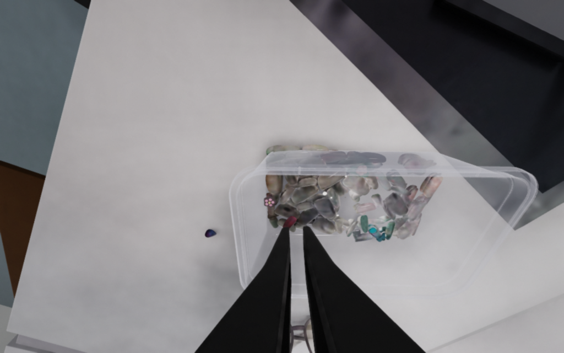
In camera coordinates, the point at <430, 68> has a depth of 5.2 inches.
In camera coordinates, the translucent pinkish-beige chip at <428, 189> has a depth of 6.5 inches.
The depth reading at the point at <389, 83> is 5.4 inches.
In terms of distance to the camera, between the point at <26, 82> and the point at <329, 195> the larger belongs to the point at <26, 82>.
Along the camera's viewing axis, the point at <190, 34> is 4.9 inches out.
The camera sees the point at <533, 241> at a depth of 8.2 inches.
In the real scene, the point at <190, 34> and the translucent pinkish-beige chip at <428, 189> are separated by 7.7 inches, point to point.
